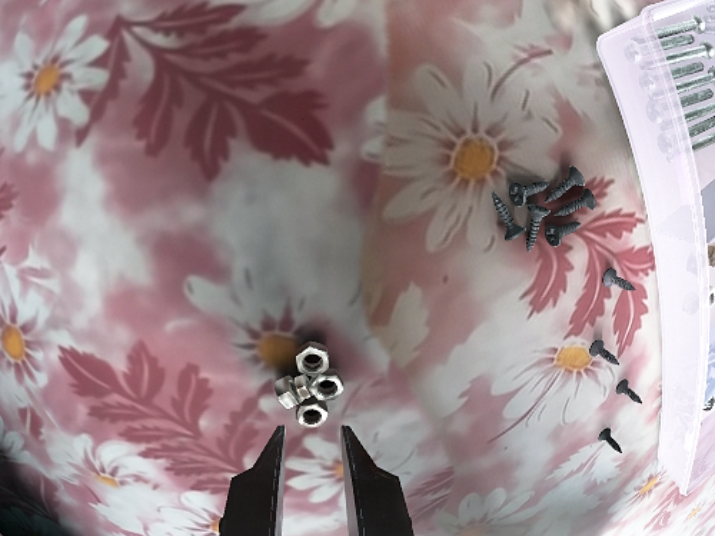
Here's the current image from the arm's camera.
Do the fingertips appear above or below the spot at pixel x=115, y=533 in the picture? Above.
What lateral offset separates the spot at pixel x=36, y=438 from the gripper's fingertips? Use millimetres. left: 130
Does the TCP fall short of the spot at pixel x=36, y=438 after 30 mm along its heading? No.
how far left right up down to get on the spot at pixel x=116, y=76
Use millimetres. left: 64, then up: 118
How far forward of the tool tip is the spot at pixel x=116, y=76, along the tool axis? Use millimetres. 12
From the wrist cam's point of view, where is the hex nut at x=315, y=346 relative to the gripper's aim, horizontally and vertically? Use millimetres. right: 1, then up: 29
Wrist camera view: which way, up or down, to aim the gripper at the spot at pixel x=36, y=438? down
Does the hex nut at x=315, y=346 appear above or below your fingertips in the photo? Above.
